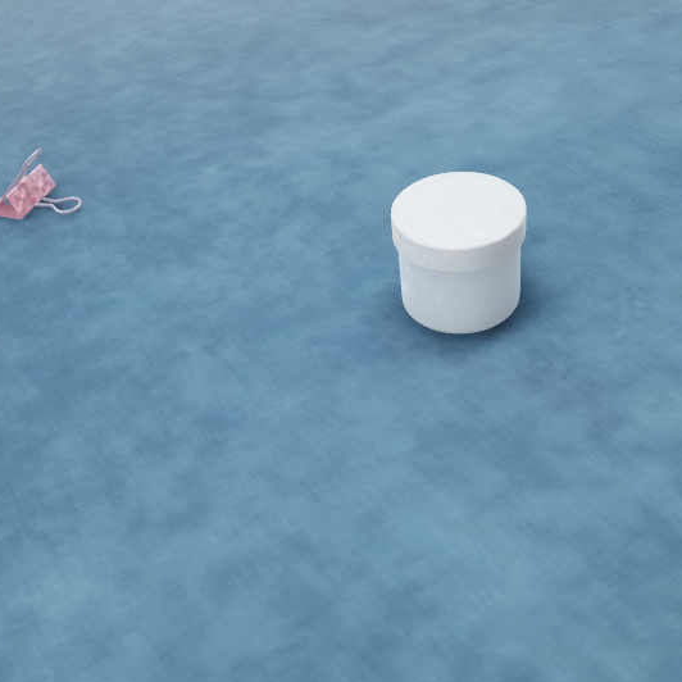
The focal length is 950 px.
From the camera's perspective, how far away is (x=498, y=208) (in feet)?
1.222

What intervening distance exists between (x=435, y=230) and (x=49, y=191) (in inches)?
9.45

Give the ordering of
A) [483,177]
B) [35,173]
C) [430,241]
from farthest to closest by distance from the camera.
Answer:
[35,173] → [483,177] → [430,241]

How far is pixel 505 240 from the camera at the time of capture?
1.183ft

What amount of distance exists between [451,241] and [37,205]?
0.804ft

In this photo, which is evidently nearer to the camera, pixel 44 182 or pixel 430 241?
pixel 430 241

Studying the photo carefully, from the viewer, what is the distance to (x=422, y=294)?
0.382 metres

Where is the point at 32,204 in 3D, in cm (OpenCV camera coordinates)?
(-16.2, -7.2, 49.5)

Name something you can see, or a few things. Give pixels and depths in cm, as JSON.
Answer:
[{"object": "white round jar", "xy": [441, 304], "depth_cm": 37.9}, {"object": "pink binder clip", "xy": [39, 181], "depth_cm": 50.0}]

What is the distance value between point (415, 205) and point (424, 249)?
0.026m

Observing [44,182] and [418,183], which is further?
[44,182]

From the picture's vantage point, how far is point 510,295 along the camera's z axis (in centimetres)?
38.6

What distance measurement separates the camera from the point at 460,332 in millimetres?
388

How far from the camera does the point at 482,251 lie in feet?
1.176

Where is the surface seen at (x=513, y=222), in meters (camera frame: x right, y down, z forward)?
(0.066, -0.046, 0.364)

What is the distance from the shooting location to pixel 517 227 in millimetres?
363

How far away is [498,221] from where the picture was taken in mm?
366

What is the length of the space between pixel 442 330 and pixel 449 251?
4.2cm
